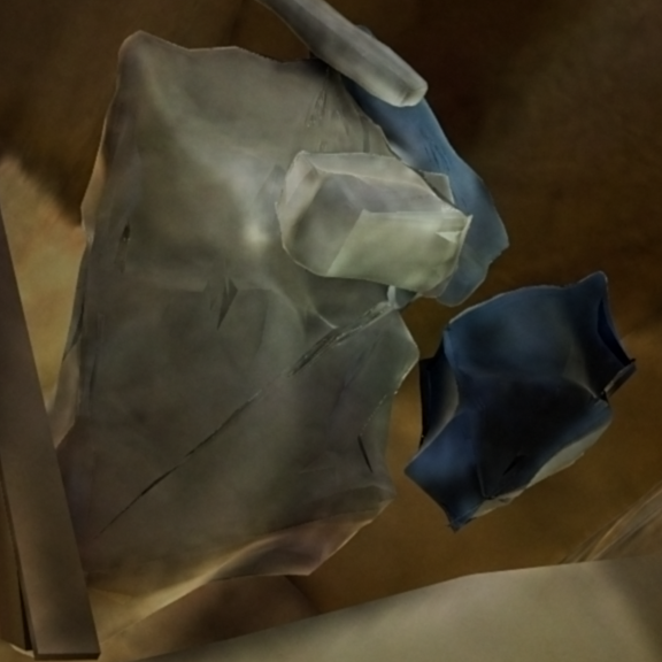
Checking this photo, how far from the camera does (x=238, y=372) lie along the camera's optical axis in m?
0.19

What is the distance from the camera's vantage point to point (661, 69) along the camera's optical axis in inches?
13.85

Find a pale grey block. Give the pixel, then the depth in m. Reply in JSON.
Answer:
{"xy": [343, 226], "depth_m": 0.193}

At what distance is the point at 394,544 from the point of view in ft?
1.77

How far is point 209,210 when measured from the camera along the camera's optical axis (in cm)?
21.2

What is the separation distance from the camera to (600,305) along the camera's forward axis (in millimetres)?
250

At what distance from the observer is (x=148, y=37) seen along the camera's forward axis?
8.97 inches

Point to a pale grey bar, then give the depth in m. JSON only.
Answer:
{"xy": [403, 85], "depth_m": 0.239}

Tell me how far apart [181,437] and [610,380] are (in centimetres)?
9.4

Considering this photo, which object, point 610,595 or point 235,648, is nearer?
point 235,648

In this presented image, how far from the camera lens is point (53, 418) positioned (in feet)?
0.59

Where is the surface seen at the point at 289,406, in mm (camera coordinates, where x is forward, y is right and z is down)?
(189, -6, 11)

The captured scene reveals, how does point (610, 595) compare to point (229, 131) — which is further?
point (229, 131)

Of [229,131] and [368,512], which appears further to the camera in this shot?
[229,131]

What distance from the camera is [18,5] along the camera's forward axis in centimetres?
29.2

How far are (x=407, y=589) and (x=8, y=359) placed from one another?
0.44 meters

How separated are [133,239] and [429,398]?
2.28 inches

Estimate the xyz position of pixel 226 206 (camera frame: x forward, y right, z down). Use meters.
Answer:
(0.213, -0.016, -0.020)

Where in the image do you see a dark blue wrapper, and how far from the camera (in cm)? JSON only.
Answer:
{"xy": [484, 449], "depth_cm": 20.6}

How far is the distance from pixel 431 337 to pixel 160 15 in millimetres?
146
